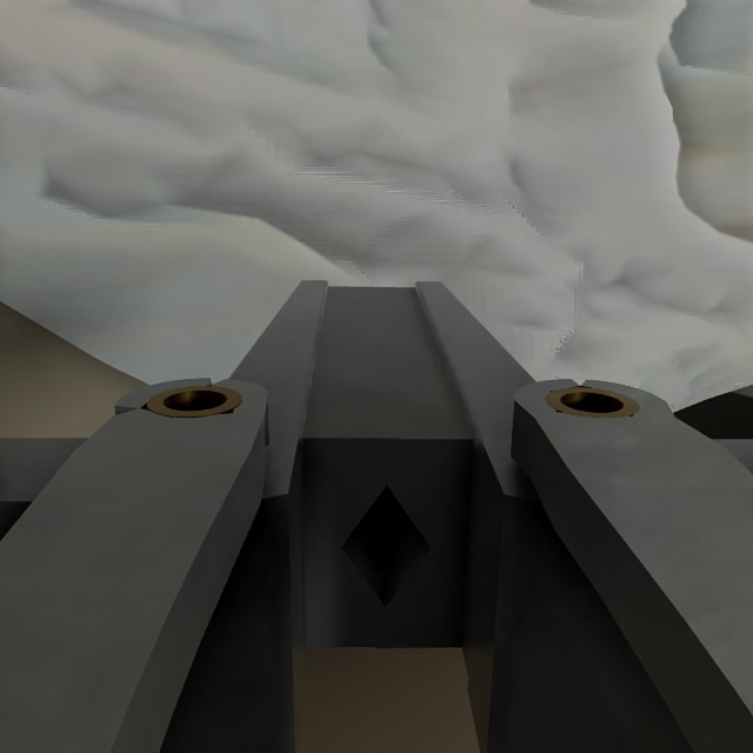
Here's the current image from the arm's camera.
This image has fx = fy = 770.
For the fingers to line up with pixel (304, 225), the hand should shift 1.5 centimeters left.
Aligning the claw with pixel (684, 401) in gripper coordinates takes 10.2 centimeters right and 5.0 centimeters down.
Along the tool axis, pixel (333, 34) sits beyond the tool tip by 8.3 centimeters.
